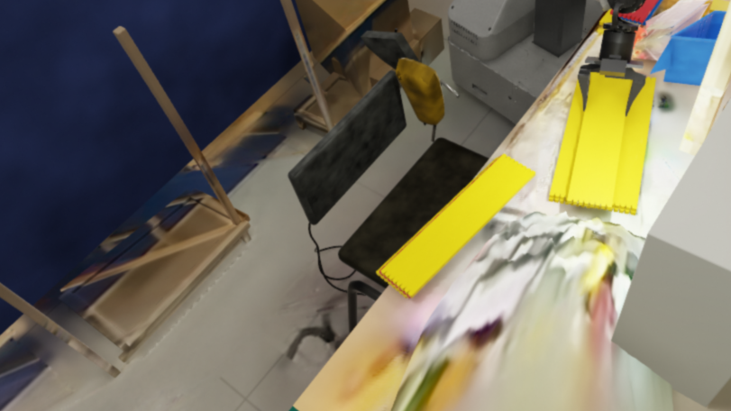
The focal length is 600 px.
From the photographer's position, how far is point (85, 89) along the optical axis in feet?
6.37

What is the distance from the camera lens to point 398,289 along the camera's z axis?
1.04m

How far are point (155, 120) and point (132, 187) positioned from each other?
0.27 metres

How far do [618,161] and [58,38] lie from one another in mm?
1595

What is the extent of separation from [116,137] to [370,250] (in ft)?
3.73

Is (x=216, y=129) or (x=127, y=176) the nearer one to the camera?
(x=127, y=176)

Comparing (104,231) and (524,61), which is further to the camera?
(104,231)

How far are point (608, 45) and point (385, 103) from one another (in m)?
0.52

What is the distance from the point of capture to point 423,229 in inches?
42.93

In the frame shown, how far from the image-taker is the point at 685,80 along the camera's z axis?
1.20 m

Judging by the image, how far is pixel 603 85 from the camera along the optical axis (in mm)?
1193

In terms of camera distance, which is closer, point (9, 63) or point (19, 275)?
point (9, 63)

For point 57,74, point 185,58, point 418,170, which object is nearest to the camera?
point 418,170

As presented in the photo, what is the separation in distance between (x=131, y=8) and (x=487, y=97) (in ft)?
4.03

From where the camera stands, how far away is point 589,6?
6.989 feet

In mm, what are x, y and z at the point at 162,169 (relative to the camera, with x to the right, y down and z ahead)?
(-769, -135, 2320)

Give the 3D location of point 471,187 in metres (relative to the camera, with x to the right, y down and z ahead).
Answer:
(0.198, -0.034, 1.115)

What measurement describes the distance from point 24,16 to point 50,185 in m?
0.54

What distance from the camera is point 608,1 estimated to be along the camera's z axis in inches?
42.14

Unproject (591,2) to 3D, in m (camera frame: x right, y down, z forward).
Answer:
(0.814, -0.730, 2.142)

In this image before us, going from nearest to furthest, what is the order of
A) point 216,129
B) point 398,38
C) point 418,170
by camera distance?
point 398,38
point 418,170
point 216,129

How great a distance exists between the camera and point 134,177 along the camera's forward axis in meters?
2.23

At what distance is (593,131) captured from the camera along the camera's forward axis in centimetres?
112.9
